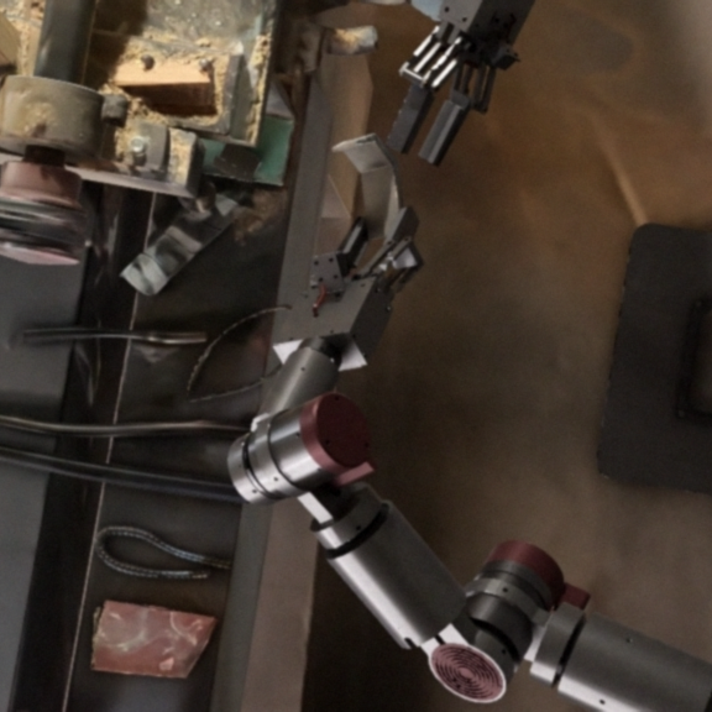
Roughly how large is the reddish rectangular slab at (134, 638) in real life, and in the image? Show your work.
True size ~ 12.3 cm
Edge pixels: (94, 633), (204, 647)
Apparent size = sqrt((204 - 94)**2 + (647 - 633)**2) = 111 px
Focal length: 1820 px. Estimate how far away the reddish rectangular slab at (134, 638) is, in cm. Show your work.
Distance from the camera = focal length * true size / apparent size = 1820 * 12.3 / 111 = 201.7 cm
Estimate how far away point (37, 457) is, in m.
2.00
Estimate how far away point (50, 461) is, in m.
2.00
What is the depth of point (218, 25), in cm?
178.8
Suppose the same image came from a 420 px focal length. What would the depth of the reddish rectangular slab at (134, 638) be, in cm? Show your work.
Distance from the camera = focal length * true size / apparent size = 420 * 12.3 / 111 = 46.5 cm
